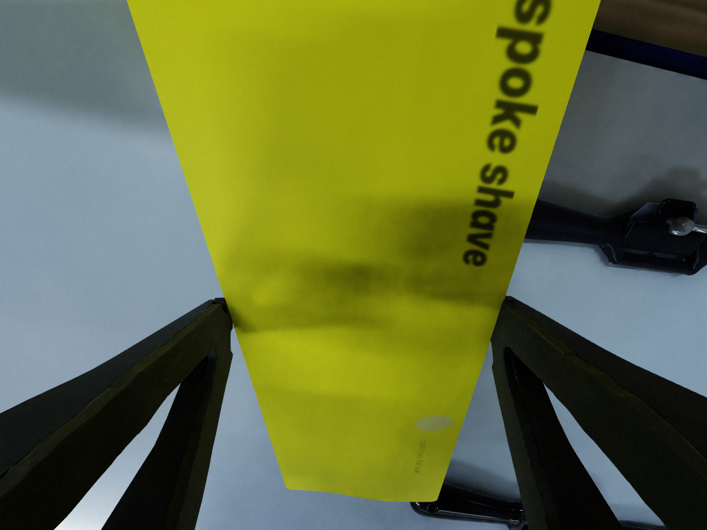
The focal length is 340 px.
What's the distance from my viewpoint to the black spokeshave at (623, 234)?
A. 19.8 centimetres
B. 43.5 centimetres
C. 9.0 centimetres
A
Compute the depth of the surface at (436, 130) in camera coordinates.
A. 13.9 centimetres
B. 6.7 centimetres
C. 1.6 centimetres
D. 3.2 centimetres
B
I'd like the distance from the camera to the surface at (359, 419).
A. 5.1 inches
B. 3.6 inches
A
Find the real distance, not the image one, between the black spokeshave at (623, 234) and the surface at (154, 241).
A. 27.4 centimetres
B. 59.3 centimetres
A
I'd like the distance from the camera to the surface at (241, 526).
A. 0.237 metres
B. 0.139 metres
A
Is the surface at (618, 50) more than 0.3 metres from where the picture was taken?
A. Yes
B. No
B
